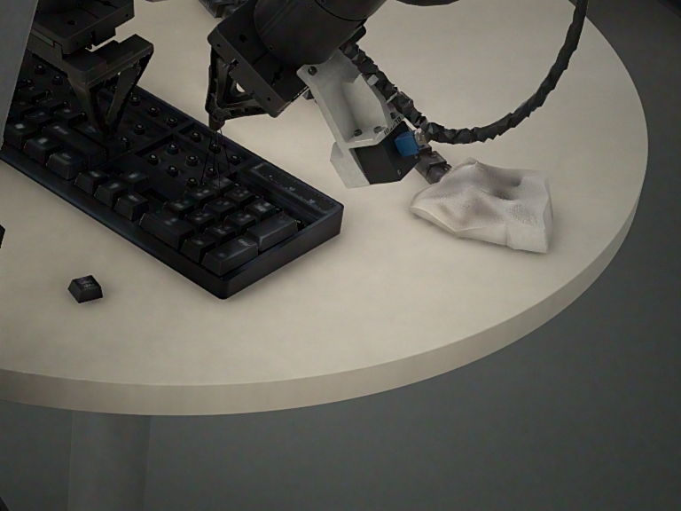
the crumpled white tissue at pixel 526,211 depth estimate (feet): 4.3
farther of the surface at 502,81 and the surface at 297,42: surface at 502,81
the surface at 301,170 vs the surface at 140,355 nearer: surface at 140,355
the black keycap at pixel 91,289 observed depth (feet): 3.9
